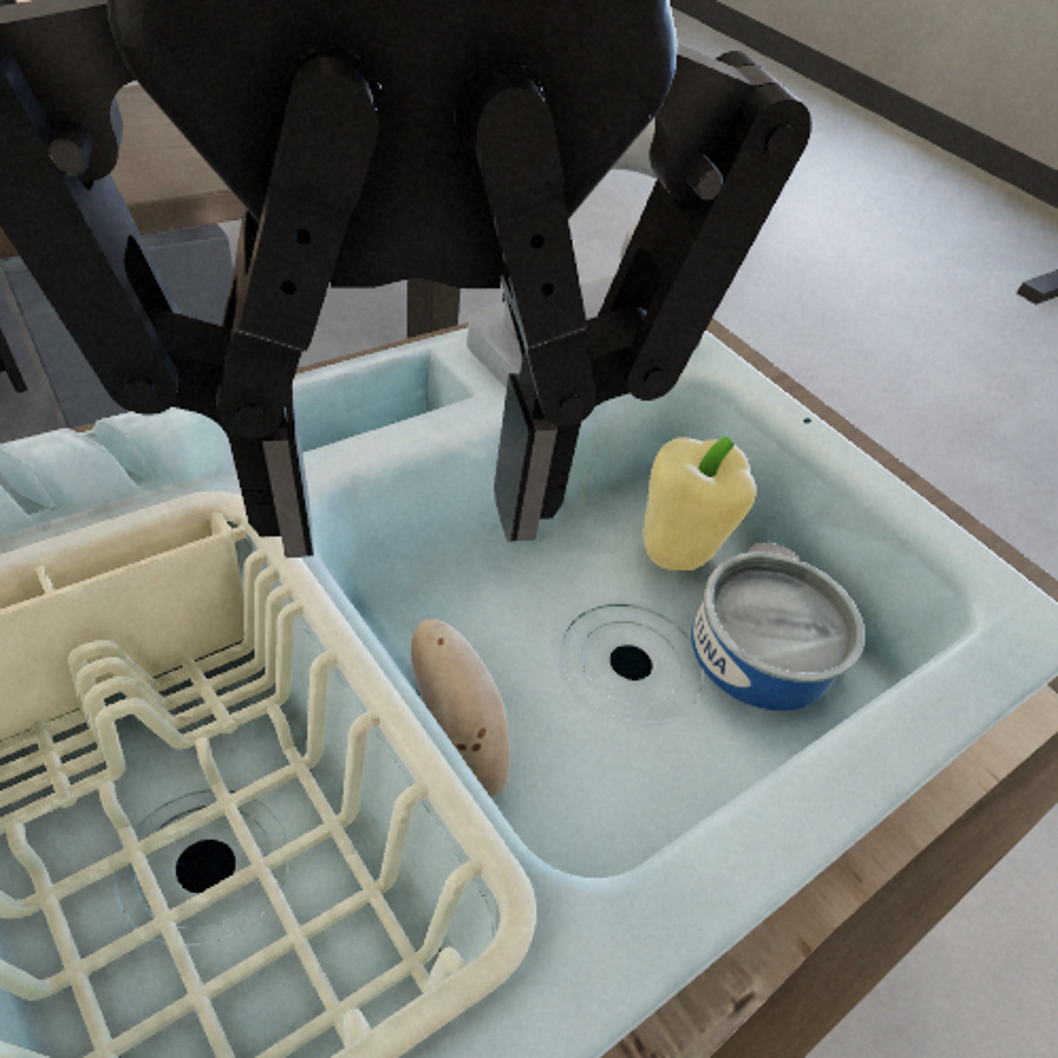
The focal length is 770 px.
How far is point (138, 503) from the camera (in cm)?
25.9
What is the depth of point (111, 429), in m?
0.26
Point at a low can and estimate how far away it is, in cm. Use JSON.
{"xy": [749, 688], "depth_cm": 30.3}
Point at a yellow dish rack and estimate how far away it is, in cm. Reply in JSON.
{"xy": [149, 618], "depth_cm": 24.8}
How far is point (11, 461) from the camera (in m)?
0.24
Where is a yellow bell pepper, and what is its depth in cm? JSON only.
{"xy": [696, 471], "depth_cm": 31.4}
